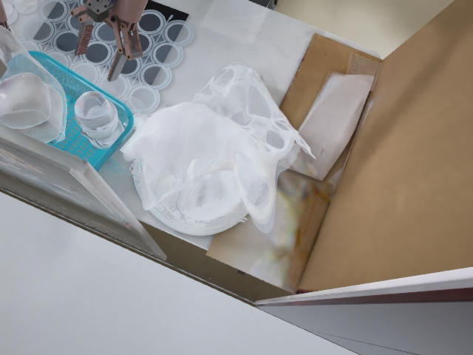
[INFO] width of the translucent ring sheet at pixel [174, 33] (inches): 2
[INFO] the translucent ring sheet at pixel [174, 33] depth (inches): 38
